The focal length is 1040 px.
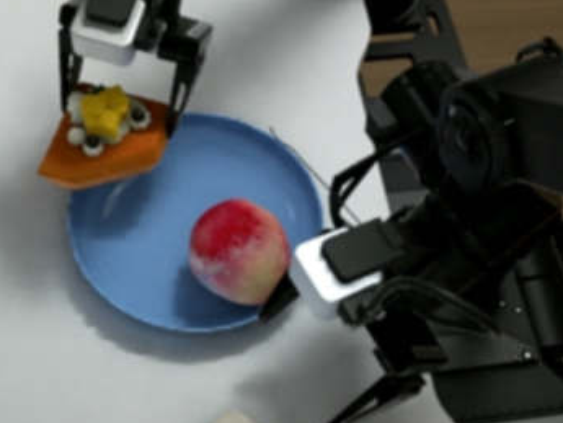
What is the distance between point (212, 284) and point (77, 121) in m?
0.160

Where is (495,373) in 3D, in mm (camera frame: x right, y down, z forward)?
(181, 137, 895)

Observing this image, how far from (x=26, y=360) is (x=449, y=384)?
1.164ft

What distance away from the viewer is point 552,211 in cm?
61.2

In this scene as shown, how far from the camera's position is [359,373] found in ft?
2.557

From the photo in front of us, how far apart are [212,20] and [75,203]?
0.242 metres

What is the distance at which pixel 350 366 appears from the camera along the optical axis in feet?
2.564

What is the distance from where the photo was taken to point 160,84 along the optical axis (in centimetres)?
90.4

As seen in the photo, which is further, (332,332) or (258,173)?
(258,173)

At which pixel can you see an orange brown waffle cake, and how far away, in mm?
[115, 147], 769 mm

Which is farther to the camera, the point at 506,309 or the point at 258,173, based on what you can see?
the point at 506,309

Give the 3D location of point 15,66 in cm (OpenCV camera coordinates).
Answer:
(-23.3, -12.7, 89.9)

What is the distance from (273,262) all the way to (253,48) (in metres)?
0.258

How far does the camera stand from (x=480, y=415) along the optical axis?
2.859 ft

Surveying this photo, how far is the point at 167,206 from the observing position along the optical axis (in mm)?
835

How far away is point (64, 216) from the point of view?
824mm

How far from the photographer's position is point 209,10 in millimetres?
955

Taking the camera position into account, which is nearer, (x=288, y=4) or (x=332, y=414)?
(x=332, y=414)
